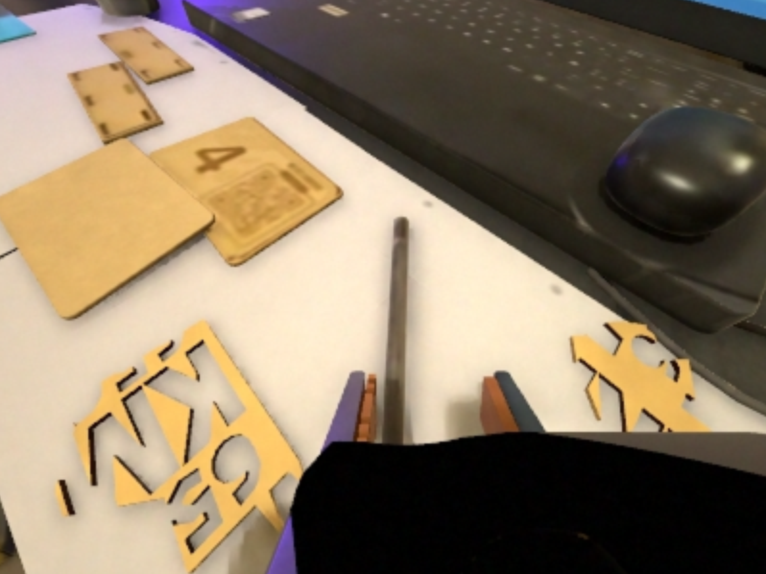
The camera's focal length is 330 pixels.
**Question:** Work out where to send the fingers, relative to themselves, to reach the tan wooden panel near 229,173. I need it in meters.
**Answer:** left by 0.105, up by 0.058, forward by 0.116

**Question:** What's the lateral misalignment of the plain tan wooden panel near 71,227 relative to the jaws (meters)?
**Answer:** left by 0.166

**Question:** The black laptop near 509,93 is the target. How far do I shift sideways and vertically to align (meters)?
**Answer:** right by 0.063, up by 0.108

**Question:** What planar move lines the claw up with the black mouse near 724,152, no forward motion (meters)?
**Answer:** right by 0.119, up by 0.066

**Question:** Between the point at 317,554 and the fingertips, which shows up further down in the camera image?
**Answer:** the point at 317,554

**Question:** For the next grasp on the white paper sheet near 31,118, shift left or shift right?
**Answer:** left

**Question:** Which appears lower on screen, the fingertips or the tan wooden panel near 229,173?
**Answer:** the fingertips

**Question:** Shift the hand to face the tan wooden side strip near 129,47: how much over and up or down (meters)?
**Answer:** left by 0.226, up by 0.154

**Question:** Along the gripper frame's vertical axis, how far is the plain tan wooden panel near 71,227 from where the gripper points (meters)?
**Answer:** up by 0.034

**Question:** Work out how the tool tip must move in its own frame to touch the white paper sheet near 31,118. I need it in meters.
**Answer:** left by 0.246, up by 0.092, forward by 0.155

